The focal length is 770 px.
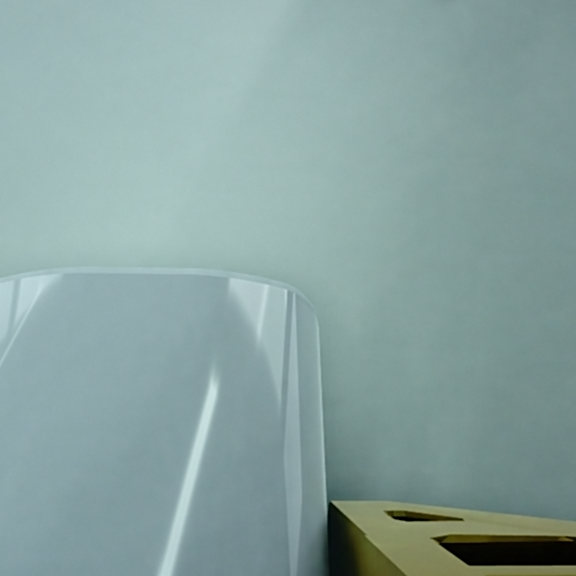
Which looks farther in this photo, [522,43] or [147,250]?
[522,43]

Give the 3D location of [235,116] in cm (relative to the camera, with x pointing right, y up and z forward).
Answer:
(-0.9, 2.9, 13.1)

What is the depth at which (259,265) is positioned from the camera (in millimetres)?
115

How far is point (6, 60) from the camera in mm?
136

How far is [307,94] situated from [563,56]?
49 mm

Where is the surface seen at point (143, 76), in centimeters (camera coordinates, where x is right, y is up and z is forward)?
(-2.6, 3.8, 13.5)

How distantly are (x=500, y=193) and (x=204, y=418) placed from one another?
8.0 cm

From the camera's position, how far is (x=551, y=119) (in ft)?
0.441

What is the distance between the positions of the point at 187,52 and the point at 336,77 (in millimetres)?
27

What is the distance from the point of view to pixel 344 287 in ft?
0.373

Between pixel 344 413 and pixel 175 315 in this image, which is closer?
pixel 175 315

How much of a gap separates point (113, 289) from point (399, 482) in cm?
4.7

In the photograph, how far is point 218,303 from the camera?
0.071 m

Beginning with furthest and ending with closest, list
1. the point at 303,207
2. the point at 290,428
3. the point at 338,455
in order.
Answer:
the point at 303,207, the point at 338,455, the point at 290,428

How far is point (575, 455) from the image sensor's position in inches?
4.00

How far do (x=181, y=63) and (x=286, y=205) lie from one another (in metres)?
0.037

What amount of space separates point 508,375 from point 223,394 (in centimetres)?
5.7

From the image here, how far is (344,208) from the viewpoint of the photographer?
0.399 feet

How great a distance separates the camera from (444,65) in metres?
0.140

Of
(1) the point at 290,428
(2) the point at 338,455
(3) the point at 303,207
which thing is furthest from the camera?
(3) the point at 303,207

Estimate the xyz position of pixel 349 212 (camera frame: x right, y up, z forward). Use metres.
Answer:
(0.010, 0.012, 0.121)

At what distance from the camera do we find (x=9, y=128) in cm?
12.7

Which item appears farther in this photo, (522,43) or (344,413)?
(522,43)
